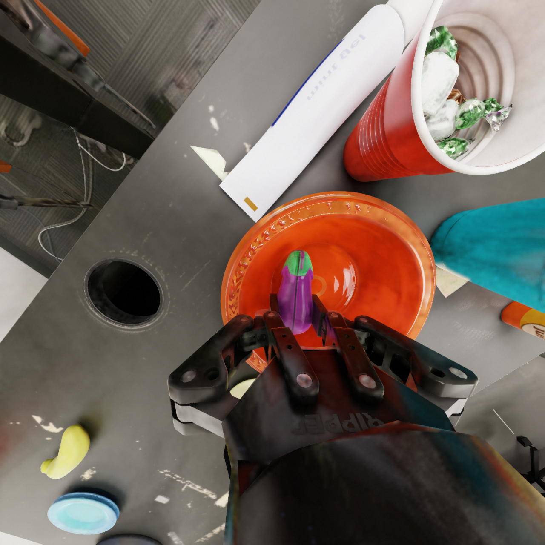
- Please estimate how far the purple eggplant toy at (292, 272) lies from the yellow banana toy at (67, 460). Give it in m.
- Around 0.366 meters
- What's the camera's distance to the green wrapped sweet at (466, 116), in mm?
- Around 92 millimeters
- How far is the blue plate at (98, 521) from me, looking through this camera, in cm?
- Around 28.9 centimeters
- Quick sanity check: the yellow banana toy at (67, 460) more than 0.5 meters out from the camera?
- No
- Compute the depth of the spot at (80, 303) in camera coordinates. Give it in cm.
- Around 18.9 centimeters
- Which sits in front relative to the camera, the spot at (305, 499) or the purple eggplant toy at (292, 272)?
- The spot at (305, 499)
